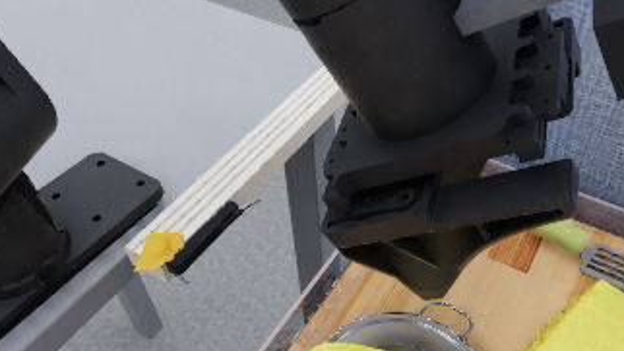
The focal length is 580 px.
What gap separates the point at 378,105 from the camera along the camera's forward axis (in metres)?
0.21

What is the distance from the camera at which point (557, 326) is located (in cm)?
34.4

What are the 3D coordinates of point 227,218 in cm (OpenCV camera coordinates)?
(-5.7, 3.1, 42.8)

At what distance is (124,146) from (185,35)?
16.7 cm

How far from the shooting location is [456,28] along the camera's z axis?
0.20m

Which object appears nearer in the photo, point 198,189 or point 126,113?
point 198,189

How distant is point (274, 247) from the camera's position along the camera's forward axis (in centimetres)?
157.6

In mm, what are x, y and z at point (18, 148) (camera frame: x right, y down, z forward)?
(-146, -13, 321)

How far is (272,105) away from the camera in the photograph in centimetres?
53.1

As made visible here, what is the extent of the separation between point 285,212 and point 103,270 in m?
1.26

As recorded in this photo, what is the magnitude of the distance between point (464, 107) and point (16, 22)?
57.5cm

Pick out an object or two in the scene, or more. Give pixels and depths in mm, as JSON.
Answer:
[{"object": "slotted spatula", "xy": [570, 235], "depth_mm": 382}]

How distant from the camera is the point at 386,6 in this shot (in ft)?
0.60

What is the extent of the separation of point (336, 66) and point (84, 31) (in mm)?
494

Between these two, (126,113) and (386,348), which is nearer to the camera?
(386,348)

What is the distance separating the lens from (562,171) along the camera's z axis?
19.0 cm

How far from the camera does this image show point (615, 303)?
1.153ft
